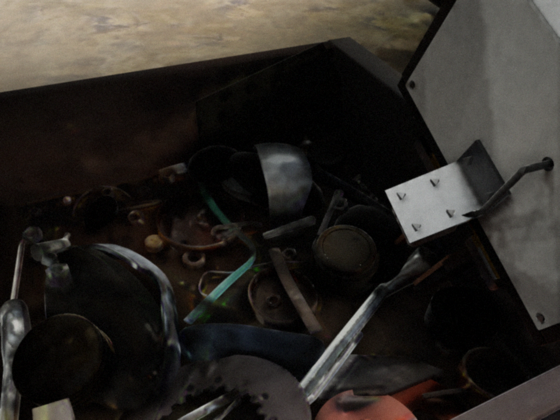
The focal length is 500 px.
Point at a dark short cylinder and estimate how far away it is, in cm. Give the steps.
Pixel: (79, 368)
Edges: (26, 334), (95, 391)
Size in pixels = √((95 - 26)² + (391 - 334)²) = 89 px
Real size ≈ 4.6 cm
Distance = focal length · real size / size in pixels = 500 · 4.6 / 89 = 25.8 cm
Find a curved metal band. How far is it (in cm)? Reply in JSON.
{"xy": [278, 158], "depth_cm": 34.5}
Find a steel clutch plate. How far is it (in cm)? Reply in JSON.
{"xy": [276, 400], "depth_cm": 24.0}
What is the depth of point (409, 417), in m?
0.255
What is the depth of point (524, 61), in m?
0.182
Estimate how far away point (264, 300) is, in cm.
30.9
